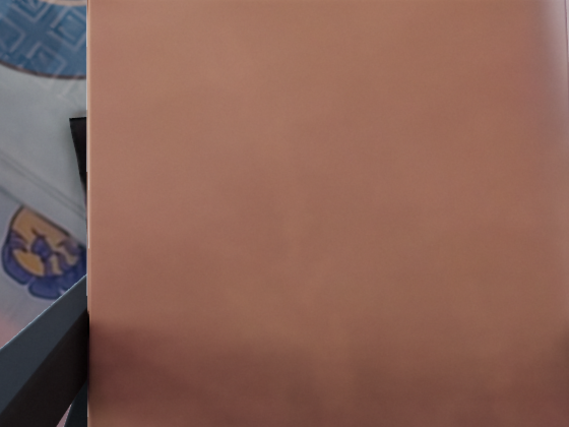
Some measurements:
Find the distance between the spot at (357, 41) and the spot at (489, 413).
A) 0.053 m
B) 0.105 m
A
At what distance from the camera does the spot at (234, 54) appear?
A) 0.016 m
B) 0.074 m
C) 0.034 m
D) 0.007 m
B
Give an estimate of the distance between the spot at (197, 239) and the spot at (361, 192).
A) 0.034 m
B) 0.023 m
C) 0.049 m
B
